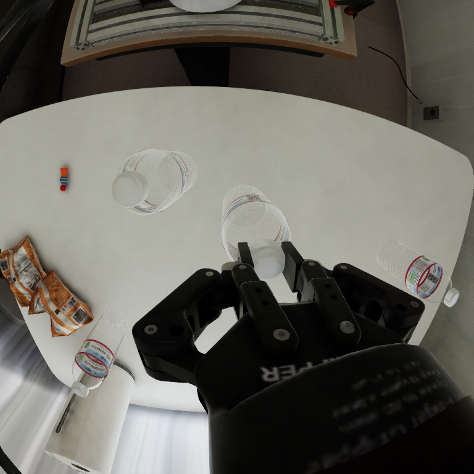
Input: From the camera, how far is the water bottle @ [93, 357]? (Unit: centimeters)
Output: 28.7
Input: From the camera, how far is the orange snack bag @ [73, 316]? (Unit: centimeters)
Output: 37.6
Input: Is the water bottle @ [93, 357] leftwards compared to the claw? Reply YES or NO.
Output: YES
Input: am i left of the orange snack bag @ [73, 316]
Reply YES or NO.
Output: NO
Input: In the wrist camera's image, what's the vertical gap between the orange snack bag @ [73, 316] and the gripper's pointing direction? (Unit: centimeters) Use signs: + is down.
Output: +21.3
